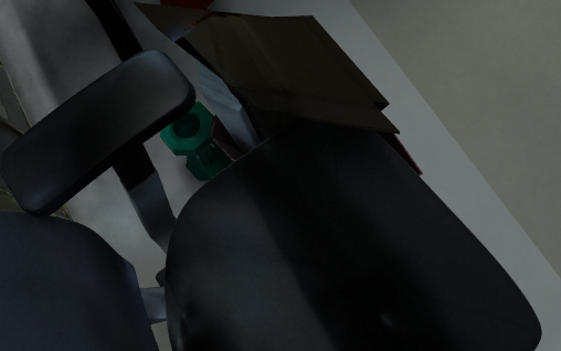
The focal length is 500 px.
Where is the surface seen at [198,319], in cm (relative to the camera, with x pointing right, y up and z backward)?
(-11.9, -20.9, -73.1)

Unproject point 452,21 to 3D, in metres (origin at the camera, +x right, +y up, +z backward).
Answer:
(0.481, 0.432, -1.399)

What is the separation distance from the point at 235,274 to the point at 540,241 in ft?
2.580

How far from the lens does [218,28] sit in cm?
83.6

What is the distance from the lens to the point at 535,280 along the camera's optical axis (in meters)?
1.145

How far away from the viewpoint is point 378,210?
29.89 inches

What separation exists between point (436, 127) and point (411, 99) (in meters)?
0.102

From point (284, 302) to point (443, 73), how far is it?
0.886 m

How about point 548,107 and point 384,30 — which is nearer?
point 548,107

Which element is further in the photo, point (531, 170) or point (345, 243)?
point (531, 170)

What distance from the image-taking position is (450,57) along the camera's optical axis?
136.2 centimetres

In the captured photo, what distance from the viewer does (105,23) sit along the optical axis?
1.451 metres

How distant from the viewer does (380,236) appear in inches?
29.45

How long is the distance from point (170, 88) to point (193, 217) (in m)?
0.273

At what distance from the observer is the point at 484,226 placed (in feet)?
3.939

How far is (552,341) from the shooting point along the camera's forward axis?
1100mm

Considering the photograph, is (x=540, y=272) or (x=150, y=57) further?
(x=540, y=272)
